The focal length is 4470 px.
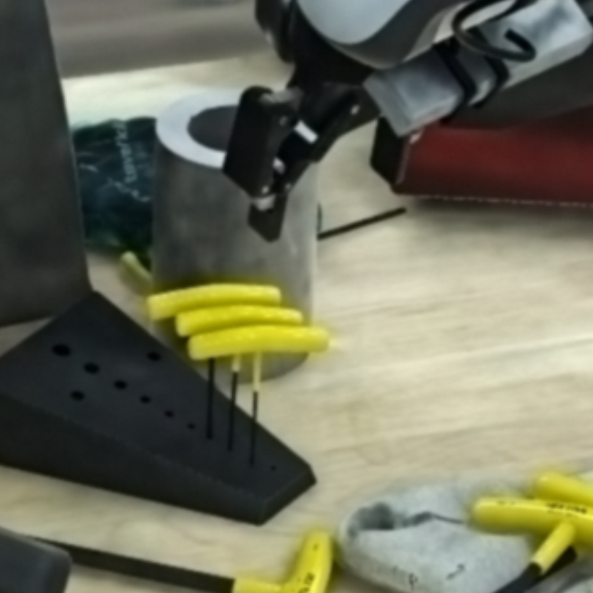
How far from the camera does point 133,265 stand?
9.273ft

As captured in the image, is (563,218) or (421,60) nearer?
(421,60)

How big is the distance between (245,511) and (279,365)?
0.159m

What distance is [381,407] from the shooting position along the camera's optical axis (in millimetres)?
2713

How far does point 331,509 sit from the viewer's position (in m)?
2.615

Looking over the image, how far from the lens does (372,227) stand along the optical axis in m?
2.900

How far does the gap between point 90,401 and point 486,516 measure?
25.3 cm

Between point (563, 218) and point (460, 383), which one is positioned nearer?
point (460, 383)

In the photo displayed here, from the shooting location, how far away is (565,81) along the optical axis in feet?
9.326

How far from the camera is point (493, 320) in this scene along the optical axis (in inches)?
110.43

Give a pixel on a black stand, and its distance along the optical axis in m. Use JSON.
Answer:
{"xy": [144, 444], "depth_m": 2.618}

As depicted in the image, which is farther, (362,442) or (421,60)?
(362,442)

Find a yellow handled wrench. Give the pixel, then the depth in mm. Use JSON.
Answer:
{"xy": [489, 513], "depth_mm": 2559}

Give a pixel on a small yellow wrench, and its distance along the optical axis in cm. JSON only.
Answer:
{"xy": [256, 293], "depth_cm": 258.6}

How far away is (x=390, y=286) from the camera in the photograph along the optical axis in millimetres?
2836

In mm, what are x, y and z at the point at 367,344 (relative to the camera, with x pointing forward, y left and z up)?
(2775, -44, -30)

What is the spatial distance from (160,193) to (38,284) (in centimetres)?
12.4

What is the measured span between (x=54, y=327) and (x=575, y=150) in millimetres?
386

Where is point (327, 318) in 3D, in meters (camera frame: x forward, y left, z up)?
(2.800, -0.020, -0.014)

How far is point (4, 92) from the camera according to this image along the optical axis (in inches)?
105.53
